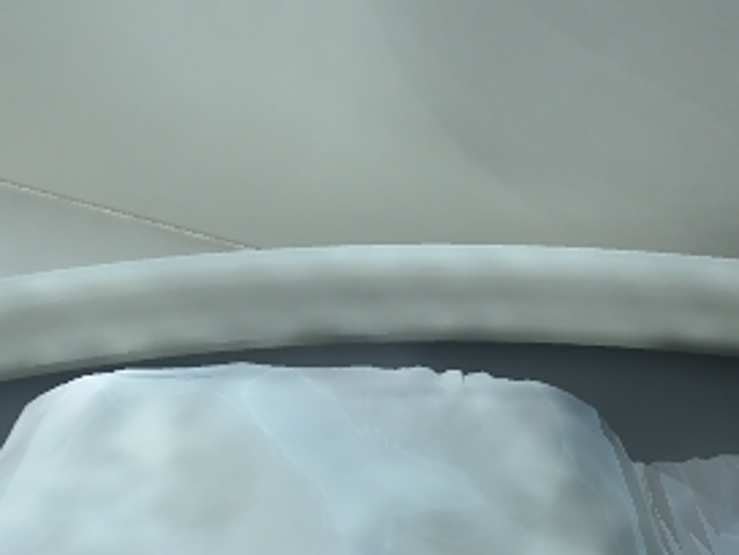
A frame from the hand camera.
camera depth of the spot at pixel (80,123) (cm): 42.0
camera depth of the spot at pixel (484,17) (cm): 37.0
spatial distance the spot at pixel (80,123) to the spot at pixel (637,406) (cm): 14.5
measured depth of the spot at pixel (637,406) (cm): 32.7
